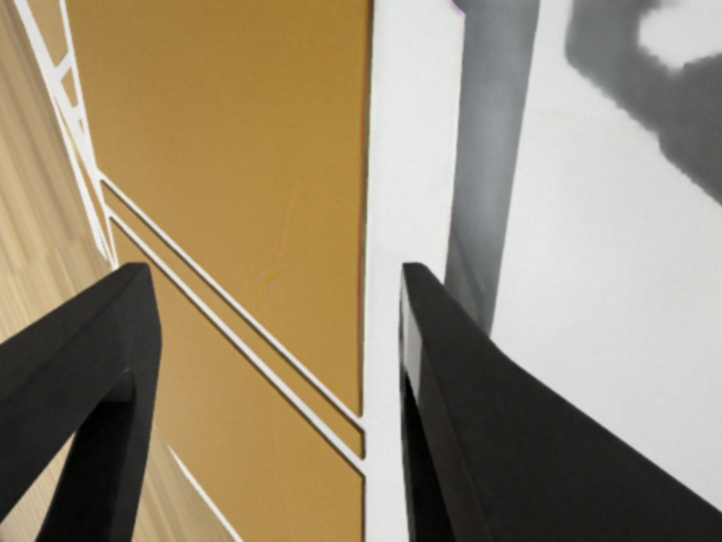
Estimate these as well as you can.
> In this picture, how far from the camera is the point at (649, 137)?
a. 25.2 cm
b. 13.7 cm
b
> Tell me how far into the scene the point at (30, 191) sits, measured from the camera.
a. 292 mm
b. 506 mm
b
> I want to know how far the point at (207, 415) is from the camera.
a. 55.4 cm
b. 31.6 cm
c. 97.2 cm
b
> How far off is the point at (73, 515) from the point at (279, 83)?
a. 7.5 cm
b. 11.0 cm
b
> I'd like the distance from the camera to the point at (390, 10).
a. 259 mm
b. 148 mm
b
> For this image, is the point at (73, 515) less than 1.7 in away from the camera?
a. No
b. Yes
a
